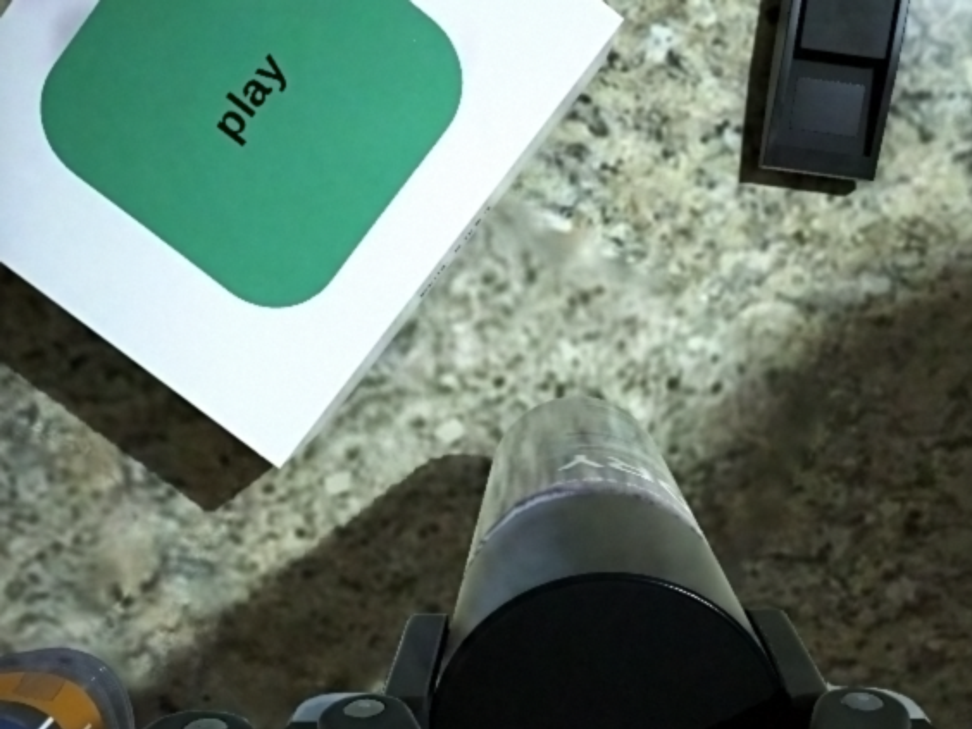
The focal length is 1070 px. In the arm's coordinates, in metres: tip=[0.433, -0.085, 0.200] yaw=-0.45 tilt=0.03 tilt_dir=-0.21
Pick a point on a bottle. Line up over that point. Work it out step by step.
Bottle: at (545, 467)
Spot straight below the gripper: (566, 493)
Error right in the image ≈ -0.008 m
Error up in the image ≈ 0.026 m
Image right, in the arm's axes = (cos(yaw), sin(yaw)) = (cos(-0.45), sin(-0.45)) = (0.900, -0.435)
Image up, in the arm's axes = (-sin(yaw), cos(yaw)) = (0.435, 0.900)
Move = error right × image right + error up × image up = -0.008 × (0.900, -0.435) + 0.026 × (0.435, 0.900) = (0.004, 0.027) m
Goal = tip + move = (0.433, -0.085) + (0.004, 0.027) = (0.437, -0.058) m
Length of the move = √(0.004² + 0.027²) = 0.027 m
Lined up already (within 0.02 m)? 0.027 ≥ 0.02, so no
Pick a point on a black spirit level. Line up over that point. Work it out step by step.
Black spirit level: at (840, 123)
Spot straight below the gripper: (566, 493)
Error right in the image ≈ 0.095 m
Error up in the image ≈ 0.112 m
Image right, in the arm's axes = (cos(yaw), sin(yaw)) = (cos(-0.45), sin(-0.45)) = (0.900, -0.435)
Image up, in the arm's axes = (-sin(yaw), cos(yaw)) = (0.435, 0.900)
Move = error right × image right + error up × image up = 0.095 × (0.900, -0.435) + 0.112 × (0.435, 0.900) = (0.134, 0.059) m
Goal = tip + move = (0.433, -0.085) + (0.134, 0.059) = (0.567, -0.026) m
Length of the move = √(0.134² + 0.059²) = 0.146 m
Lined up already (within 0.02 m)? 0.146 ≥ 0.02, so no
